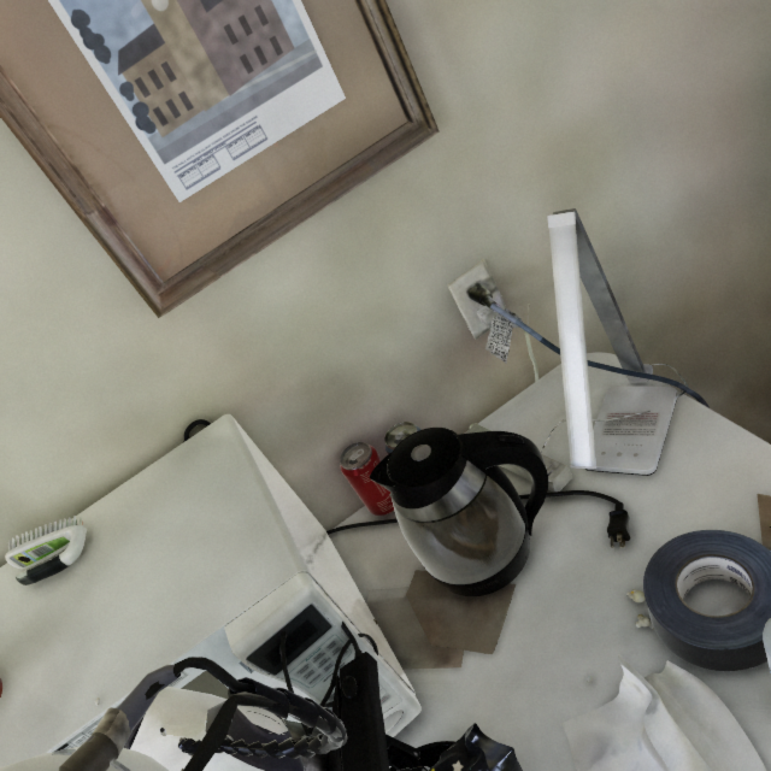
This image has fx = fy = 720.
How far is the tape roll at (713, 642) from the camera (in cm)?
82.4
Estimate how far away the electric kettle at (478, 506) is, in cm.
99.3
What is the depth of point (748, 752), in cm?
71.8
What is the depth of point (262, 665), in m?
0.735
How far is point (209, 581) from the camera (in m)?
0.794
